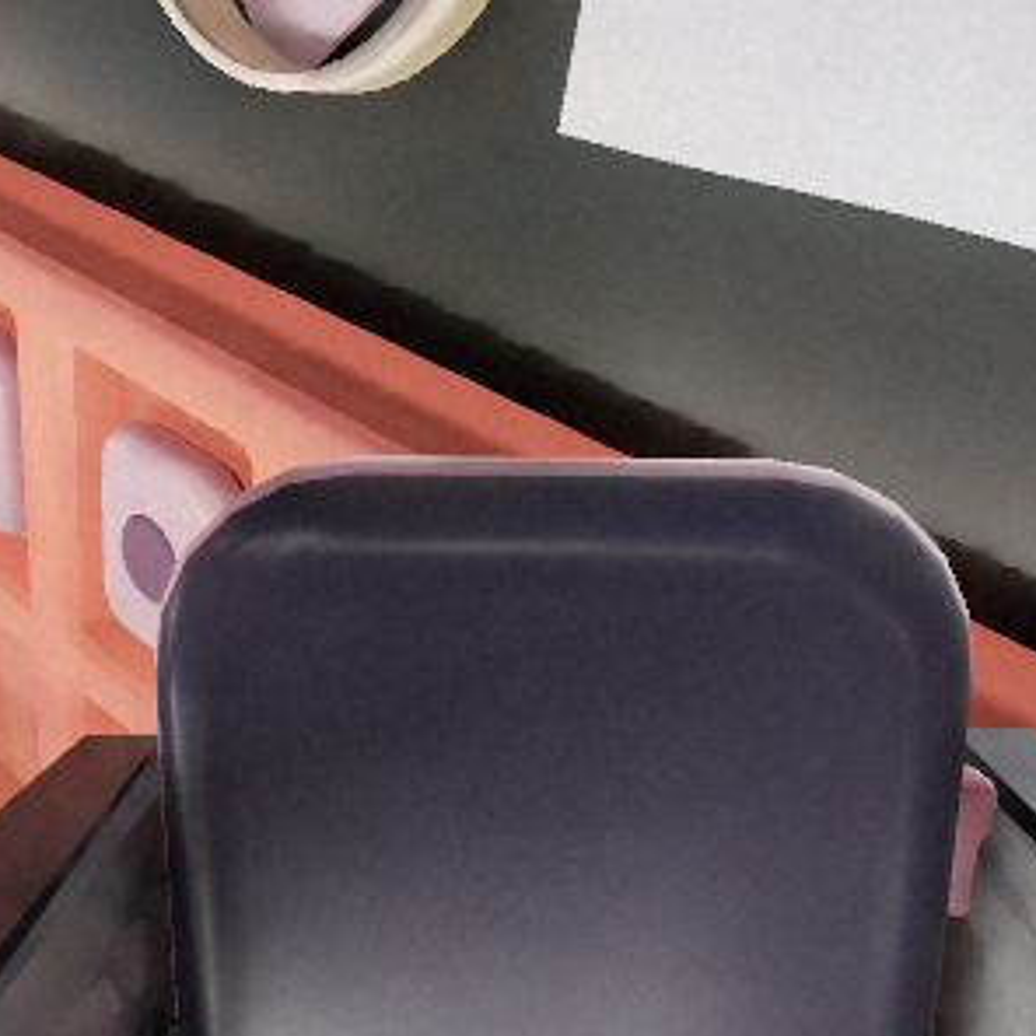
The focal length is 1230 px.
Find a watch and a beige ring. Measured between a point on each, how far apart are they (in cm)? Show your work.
Watch: at (726, 831), depth ~ 5.4 cm
Beige ring: at (393, 61), depth ~ 18.0 cm
Difference across the image ~ 9.6 cm
Depth difference = 18.0 - 5.4 = 12.6 cm
Distance = sqrt(difference across the image**2 + depth difference**2) = sqrt(9.6**2 + 12.6**2) = 15.8 cm
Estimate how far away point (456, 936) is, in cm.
5.6
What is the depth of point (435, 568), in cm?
5.2
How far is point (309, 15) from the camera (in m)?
0.20
